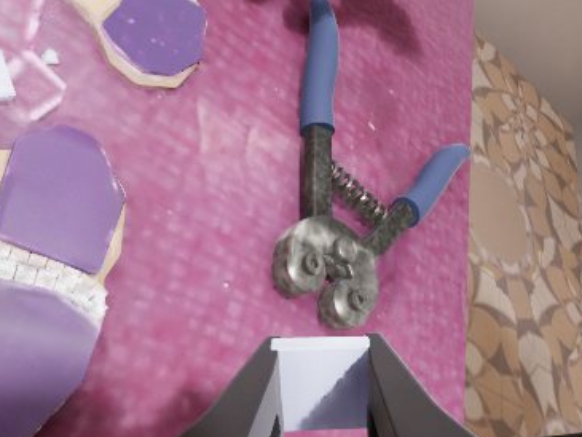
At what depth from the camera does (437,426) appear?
74 millimetres

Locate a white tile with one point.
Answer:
[313, 381]

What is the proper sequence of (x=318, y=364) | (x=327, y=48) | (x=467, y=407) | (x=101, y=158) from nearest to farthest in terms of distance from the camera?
(x=318, y=364) < (x=101, y=158) < (x=327, y=48) < (x=467, y=407)

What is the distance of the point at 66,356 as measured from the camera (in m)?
0.179

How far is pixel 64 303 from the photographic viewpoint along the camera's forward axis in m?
0.184

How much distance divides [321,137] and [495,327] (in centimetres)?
162.3

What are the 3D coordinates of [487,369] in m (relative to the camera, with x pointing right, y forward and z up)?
(0.570, 1.632, -0.435)

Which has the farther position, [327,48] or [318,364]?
[327,48]

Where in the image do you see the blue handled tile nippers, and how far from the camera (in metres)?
[305,240], 0.243 metres

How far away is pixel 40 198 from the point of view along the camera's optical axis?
0.625 feet

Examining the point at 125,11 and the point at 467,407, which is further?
the point at 467,407

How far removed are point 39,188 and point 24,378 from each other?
0.058m

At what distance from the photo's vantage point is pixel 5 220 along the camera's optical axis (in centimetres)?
18.2

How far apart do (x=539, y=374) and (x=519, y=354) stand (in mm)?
114

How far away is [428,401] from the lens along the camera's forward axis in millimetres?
81

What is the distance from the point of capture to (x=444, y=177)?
0.324 m

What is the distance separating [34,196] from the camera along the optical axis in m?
0.189

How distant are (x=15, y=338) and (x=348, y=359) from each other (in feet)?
0.364

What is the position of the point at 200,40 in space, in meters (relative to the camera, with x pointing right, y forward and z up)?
(-0.040, 0.257, 0.080)
